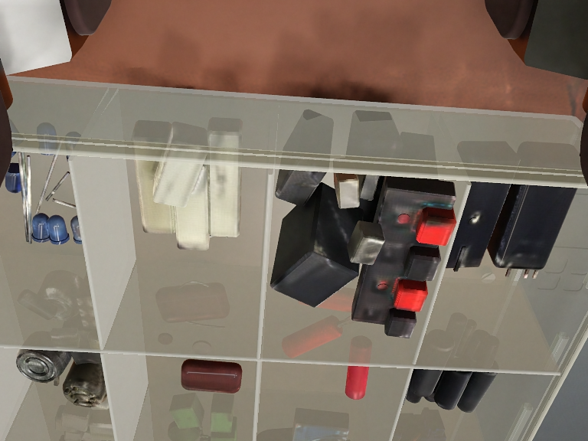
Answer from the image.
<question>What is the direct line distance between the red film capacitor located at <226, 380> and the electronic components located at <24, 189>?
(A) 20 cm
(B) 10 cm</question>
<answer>(B) 10 cm</answer>
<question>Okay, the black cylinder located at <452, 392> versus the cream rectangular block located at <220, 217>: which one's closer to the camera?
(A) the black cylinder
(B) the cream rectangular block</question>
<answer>(B) the cream rectangular block</answer>
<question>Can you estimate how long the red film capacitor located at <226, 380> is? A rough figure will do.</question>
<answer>2 cm.</answer>
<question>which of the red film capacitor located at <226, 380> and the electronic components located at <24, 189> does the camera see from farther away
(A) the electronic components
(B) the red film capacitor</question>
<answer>(B) the red film capacitor</answer>
